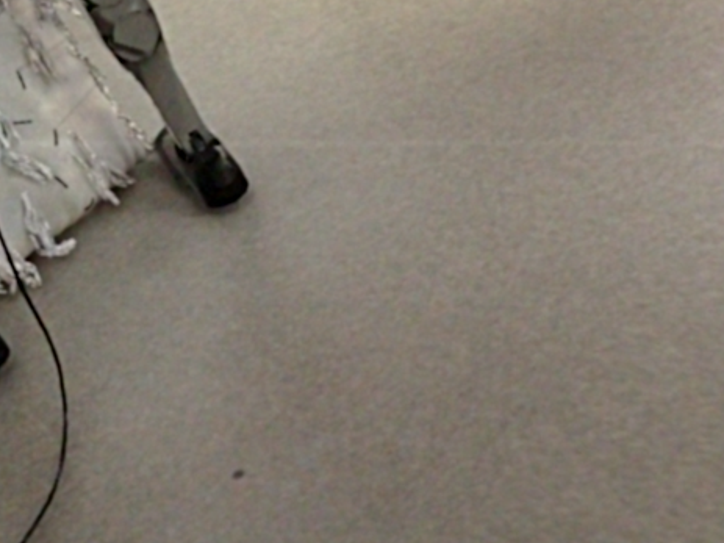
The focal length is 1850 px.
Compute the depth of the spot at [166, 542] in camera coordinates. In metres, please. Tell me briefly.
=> The spot at [166, 542] sits 1.7 metres from the camera.
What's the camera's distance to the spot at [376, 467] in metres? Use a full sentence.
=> The distance between the lens and the spot at [376, 467] is 1.7 metres.
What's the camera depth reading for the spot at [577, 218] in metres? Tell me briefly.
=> The depth at the spot at [577, 218] is 1.9 metres.
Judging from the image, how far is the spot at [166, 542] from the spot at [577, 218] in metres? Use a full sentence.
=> In the real scene, the spot at [166, 542] and the spot at [577, 218] are separated by 0.5 metres, point to point.
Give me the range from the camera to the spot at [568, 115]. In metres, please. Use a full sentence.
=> The spot at [568, 115] has a depth from the camera of 2.0 metres.
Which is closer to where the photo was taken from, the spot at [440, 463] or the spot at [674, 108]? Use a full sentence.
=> Of the spot at [440, 463] and the spot at [674, 108], nearest the camera position is the spot at [440, 463].
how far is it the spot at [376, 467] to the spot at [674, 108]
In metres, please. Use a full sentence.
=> The straight-line distance between the spot at [376, 467] and the spot at [674, 108] is 0.5 metres.
